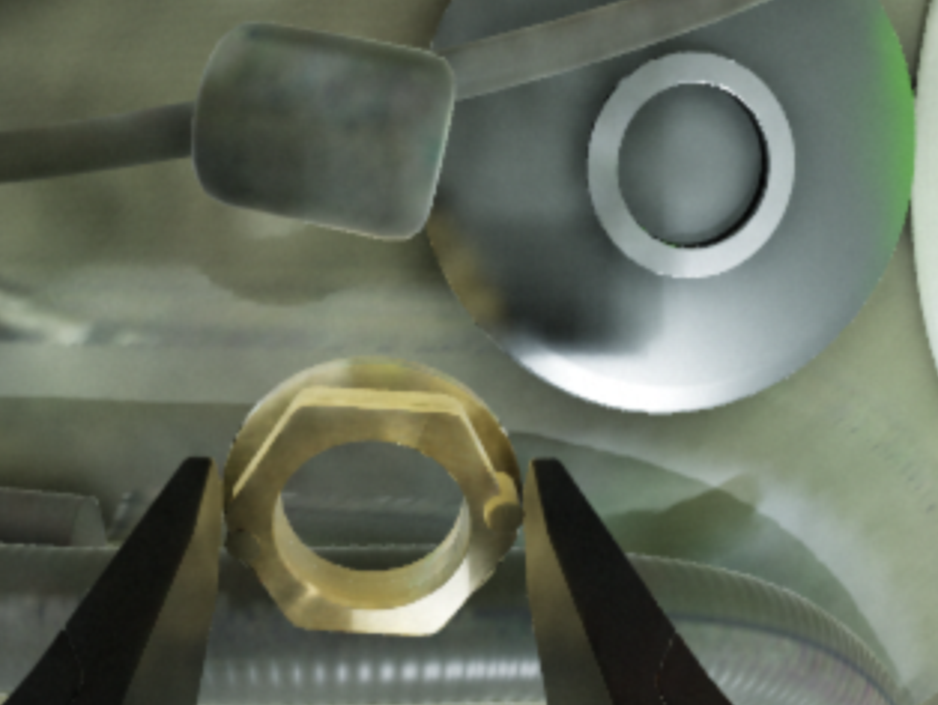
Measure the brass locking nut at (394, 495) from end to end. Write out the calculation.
Real size ≈ 4.5 cm
Edge pixels: (221, 487), (522, 501)
Size in the image = √((522 - 221)² + (501 - 487)²) = 301 px
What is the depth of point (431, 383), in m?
0.112
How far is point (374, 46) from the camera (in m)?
0.074
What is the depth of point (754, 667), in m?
0.154
